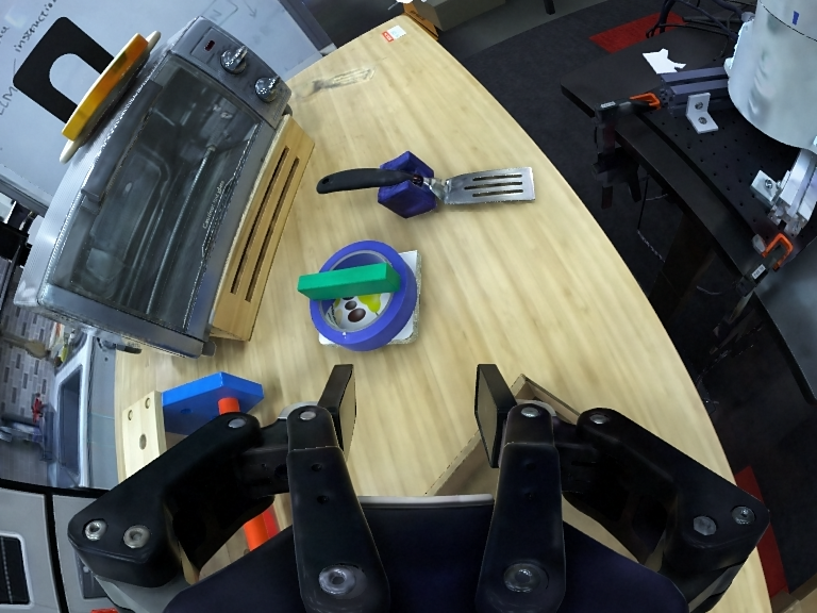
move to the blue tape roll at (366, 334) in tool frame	left: 0.039 m; down: 0.039 m; forward: 0.181 m
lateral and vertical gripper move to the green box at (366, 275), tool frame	left: 0.037 m; up: 0.013 m
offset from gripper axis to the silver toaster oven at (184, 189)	left: 0.237 m; up: 0.099 m
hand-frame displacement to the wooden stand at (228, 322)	left: 0.205 m; down: 0.051 m; forward: 0.253 m
